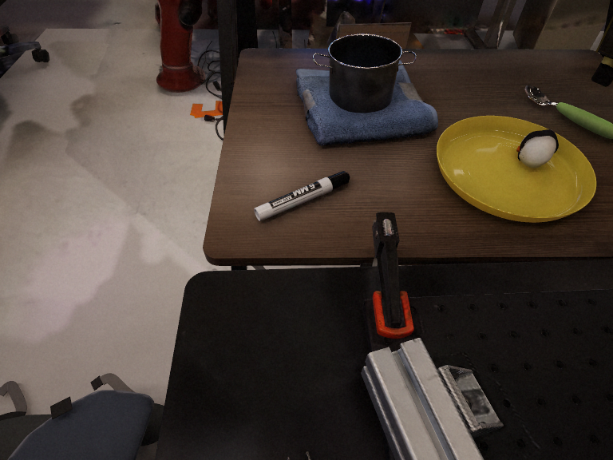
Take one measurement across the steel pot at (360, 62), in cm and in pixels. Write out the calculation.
Actual size: about 11.1 cm
Edges: (336, 104), (377, 35)
Size in pixels = sqrt((377 - 336)^2 + (104 - 35)^2) = 80 px
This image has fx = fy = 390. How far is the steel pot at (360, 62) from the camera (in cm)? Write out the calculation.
Depth = focal length * actual size / size in pixels = 390 * 11.1 / 80 = 54.1 cm
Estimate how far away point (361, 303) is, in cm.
34.2
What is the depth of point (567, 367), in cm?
29.6
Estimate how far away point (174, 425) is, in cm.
28.0
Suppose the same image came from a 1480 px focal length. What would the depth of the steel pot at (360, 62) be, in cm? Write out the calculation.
Depth = focal length * actual size / size in pixels = 1480 * 11.1 / 80 = 205.3 cm
